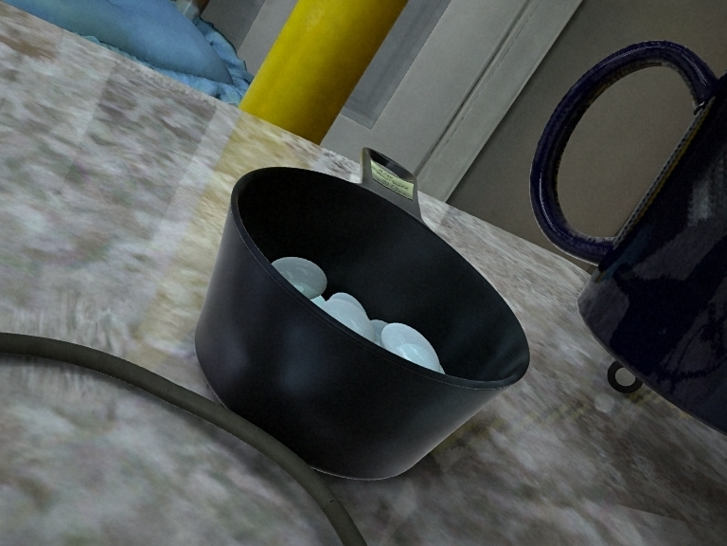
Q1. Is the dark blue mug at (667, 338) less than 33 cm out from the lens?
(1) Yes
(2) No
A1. (1)

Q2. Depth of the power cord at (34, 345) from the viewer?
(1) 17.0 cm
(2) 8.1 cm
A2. (1)

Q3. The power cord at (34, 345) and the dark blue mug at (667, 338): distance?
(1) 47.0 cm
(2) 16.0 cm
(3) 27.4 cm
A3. (2)

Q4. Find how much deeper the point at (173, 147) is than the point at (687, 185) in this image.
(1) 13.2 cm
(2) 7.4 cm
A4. (2)

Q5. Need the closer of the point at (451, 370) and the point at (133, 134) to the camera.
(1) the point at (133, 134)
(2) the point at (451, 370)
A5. (2)

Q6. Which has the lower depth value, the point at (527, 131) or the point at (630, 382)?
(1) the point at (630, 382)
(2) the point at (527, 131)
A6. (1)

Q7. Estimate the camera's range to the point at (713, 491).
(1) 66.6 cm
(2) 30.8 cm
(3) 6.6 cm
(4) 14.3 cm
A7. (2)

